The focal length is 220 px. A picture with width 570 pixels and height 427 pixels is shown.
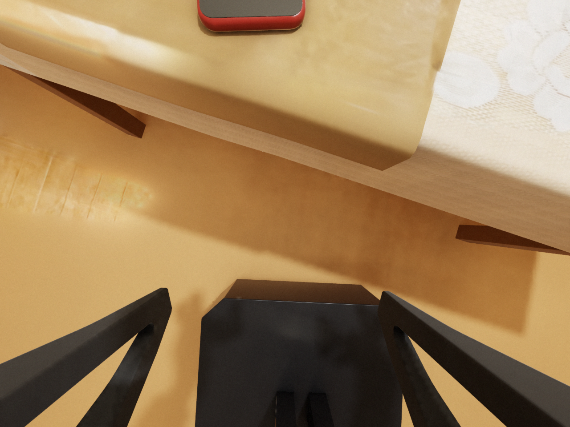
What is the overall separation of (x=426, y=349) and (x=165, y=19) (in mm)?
255

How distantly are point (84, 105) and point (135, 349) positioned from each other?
0.833 meters

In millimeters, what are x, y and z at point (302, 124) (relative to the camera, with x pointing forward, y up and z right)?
(188, 75, 15)

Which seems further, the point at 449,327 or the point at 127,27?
the point at 127,27

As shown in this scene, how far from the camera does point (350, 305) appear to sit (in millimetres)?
665

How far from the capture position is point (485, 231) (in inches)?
31.49

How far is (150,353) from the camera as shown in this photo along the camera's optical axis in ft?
0.295

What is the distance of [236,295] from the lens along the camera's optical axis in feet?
2.242

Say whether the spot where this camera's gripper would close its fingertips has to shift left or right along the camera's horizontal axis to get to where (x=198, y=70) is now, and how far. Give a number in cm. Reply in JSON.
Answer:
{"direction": "left", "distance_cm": 6.3}

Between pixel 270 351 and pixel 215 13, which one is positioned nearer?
pixel 215 13

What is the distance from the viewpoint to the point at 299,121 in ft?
0.607

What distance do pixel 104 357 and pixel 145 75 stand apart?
20.8cm

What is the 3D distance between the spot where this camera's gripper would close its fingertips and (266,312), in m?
0.609

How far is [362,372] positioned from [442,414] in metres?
0.731

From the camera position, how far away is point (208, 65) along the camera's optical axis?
0.562 ft

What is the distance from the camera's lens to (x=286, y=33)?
0.564 feet

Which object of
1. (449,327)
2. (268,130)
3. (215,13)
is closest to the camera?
(449,327)

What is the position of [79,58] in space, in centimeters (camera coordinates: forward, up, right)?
(19.6, 13.6, -18.0)

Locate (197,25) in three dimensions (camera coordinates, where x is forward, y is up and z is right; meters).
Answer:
(0.170, 0.143, -0.066)

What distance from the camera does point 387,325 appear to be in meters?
0.099

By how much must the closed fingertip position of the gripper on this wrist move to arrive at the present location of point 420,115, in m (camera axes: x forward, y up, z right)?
(0.067, 0.117, 0.109)

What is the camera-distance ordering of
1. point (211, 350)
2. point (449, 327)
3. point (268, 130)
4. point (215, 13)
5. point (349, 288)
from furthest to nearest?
point (349, 288) > point (211, 350) > point (268, 130) > point (215, 13) > point (449, 327)

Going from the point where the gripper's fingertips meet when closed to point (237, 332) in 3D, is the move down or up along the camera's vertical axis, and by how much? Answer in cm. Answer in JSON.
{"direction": "down", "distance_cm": 30.6}

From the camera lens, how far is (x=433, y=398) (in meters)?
0.079

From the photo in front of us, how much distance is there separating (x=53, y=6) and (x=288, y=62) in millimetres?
181

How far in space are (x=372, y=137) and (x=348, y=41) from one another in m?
0.076
